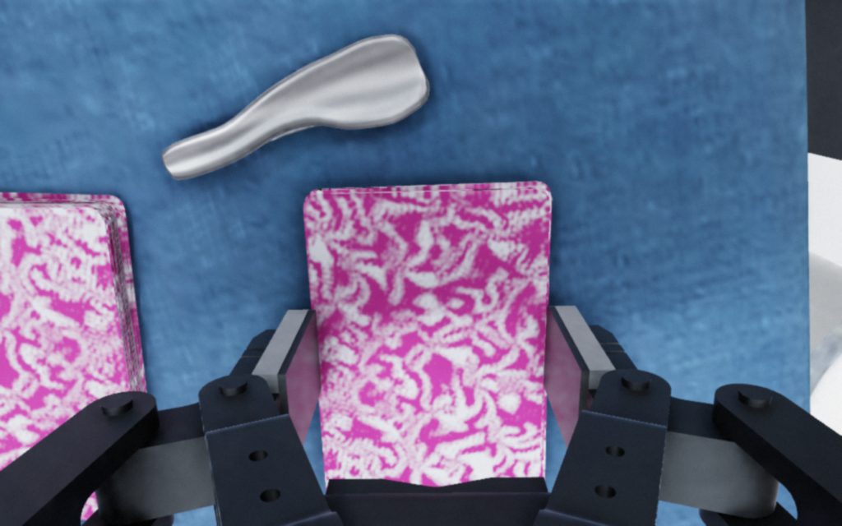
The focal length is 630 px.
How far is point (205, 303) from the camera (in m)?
0.161
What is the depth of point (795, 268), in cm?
15.5
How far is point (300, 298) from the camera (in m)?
0.160
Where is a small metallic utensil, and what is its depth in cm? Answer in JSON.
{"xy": [302, 102], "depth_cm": 13.9}
